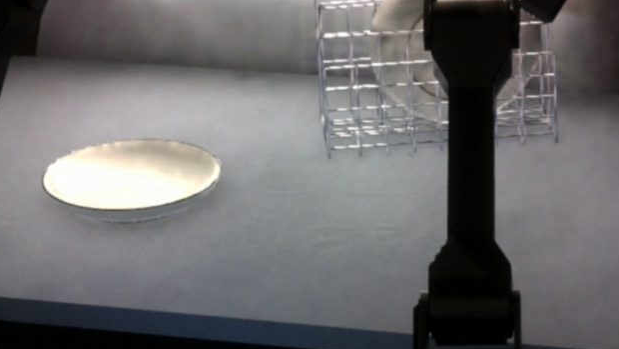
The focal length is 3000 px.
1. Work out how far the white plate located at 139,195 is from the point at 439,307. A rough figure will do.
Approximately 0.6 metres.
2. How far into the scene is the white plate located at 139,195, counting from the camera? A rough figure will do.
The camera is 3.0 metres from the white plate located at 139,195.
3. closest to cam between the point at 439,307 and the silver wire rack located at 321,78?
It's the point at 439,307.
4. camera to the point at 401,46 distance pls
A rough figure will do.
3.1 metres from the camera.
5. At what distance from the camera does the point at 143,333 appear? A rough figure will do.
About 2.8 metres.
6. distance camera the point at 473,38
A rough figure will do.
Roughly 2.6 metres from the viewpoint.
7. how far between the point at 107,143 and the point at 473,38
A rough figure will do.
Just about 0.6 metres.
